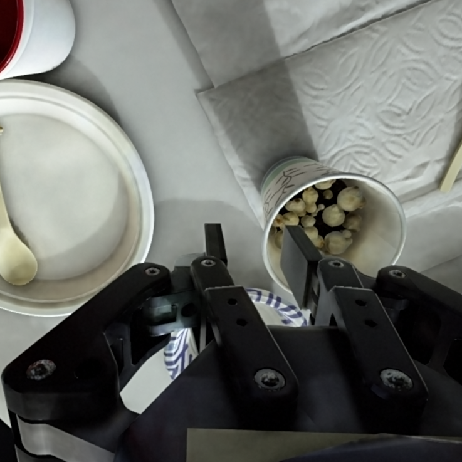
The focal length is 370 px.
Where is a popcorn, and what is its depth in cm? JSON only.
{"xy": [347, 197], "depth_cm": 26.2}
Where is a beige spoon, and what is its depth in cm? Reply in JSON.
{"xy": [24, 266], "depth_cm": 36.8}
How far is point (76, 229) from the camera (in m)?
0.357
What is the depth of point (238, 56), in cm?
29.8
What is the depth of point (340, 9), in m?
0.287
